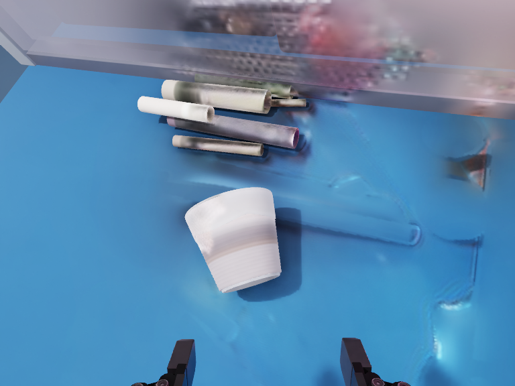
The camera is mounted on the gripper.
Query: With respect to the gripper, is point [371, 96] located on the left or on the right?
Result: Right
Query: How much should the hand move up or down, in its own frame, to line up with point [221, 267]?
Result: 1.2 centimetres down
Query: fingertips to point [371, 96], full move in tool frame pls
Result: 11.1 centimetres to the right, 10.8 centimetres up, 23.5 centimetres forward
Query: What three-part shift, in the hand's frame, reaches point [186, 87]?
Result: 8.9 centimetres to the left, 11.5 centimetres up, 28.7 centimetres forward
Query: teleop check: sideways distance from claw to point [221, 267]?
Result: 3.3 centimetres to the left
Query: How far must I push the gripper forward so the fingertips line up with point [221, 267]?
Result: 9.9 centimetres
